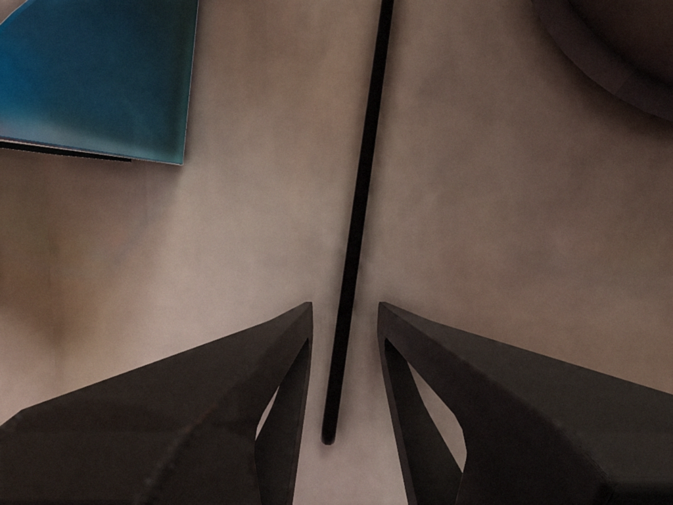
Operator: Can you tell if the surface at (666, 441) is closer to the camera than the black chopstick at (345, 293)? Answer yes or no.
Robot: Yes.
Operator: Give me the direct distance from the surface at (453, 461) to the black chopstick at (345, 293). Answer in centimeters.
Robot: 6 centimeters.
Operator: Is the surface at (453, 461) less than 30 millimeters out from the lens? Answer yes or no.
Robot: No.
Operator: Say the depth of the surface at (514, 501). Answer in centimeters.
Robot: 3 centimeters.
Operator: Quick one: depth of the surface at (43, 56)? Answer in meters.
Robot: 0.06 meters.
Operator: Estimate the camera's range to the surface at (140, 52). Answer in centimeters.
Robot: 9 centimeters.
